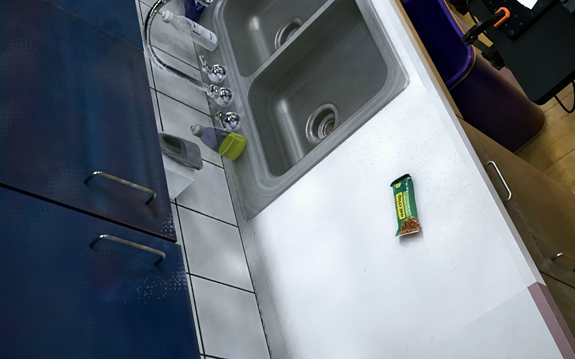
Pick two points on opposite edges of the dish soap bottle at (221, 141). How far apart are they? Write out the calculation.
True size ≈ 6.6 cm
Edge pixels: (216, 152), (228, 130)
Apparent size = √((228 - 216)² + (152 - 130)²) = 25 px
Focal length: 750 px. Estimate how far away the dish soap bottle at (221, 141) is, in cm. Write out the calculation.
Depth = focal length × true size / apparent size = 750 × 6.6 / 25 = 198.0 cm
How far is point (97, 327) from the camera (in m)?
0.889
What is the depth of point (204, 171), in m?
1.974
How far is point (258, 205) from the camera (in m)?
1.894
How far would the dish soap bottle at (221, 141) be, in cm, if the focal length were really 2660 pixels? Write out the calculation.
Depth = focal length × true size / apparent size = 2660 × 6.6 / 25 = 702.2 cm
